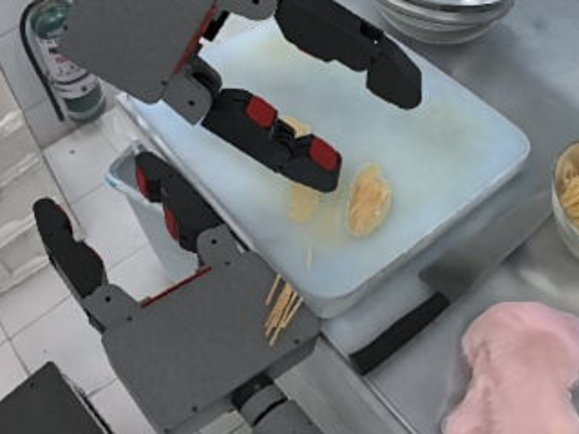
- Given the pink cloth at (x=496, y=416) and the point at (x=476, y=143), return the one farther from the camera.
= point at (x=476, y=143)
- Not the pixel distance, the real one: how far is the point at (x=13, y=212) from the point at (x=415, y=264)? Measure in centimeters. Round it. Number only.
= 120
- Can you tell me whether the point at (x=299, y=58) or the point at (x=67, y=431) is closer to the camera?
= point at (x=299, y=58)
